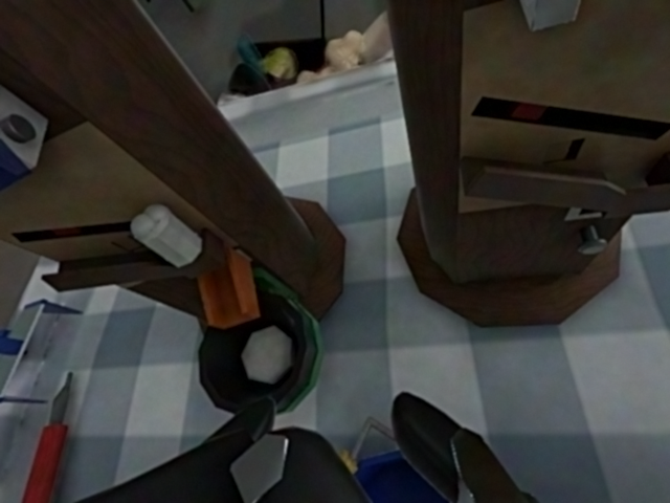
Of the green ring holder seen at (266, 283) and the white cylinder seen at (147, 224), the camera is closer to the white cylinder.
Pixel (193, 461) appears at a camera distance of 4.7 cm.
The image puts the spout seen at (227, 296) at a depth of 18.7 cm.
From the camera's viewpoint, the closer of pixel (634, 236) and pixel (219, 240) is pixel (219, 240).
